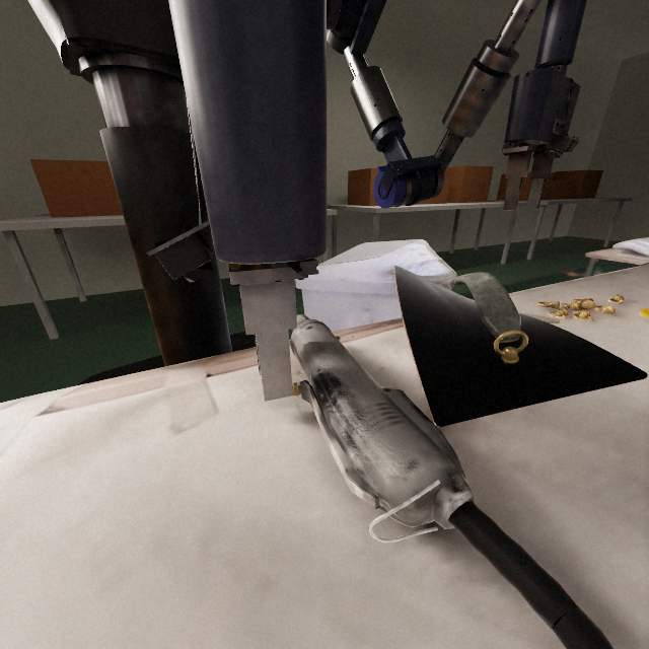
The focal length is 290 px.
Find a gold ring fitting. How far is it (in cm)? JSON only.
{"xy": [510, 352], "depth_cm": 18.9}
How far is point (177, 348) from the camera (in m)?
0.641
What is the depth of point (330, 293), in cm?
88.4
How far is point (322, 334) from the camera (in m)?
0.220
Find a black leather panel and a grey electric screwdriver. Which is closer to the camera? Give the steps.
Black leather panel: at (469, 372), depth: about 20.0 cm
Grey electric screwdriver: at (421, 463), depth: about 11.6 cm
Compare the depths: 11.6 < 20.0
Answer: grey electric screwdriver
